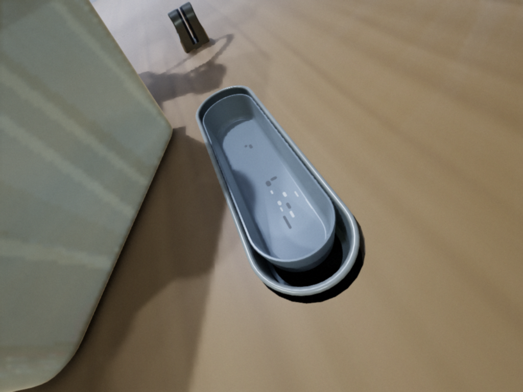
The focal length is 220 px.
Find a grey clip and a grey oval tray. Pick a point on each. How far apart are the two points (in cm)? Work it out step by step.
Grey clip: pixel (198, 33), depth: about 32.5 cm
Grey oval tray: pixel (276, 188), depth: about 18.2 cm
Gap in the image plane: about 25.4 cm
Depth gap = 32.5 - 18.2 = 14.3 cm
Straight-line distance = sqrt(gap in the image plane^2 + depth gap^2) = sqrt(25.4^2 + 14.3^2) = 29.1 cm
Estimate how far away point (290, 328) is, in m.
0.102
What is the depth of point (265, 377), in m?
0.095
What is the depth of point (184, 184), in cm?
17.8
